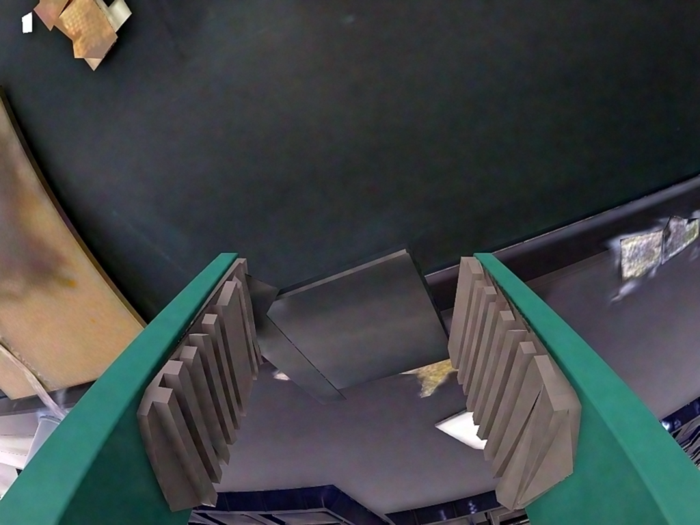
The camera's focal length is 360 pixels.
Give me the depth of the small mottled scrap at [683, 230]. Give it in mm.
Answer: About 92 mm from the camera.
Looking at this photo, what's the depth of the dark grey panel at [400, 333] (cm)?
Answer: Maybe 8.1 cm.
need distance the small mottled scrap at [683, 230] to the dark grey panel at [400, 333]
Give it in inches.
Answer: approx 4.6 in
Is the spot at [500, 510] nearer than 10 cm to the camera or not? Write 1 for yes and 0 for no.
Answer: 0
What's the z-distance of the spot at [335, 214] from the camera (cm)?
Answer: About 12.2 cm from the camera.
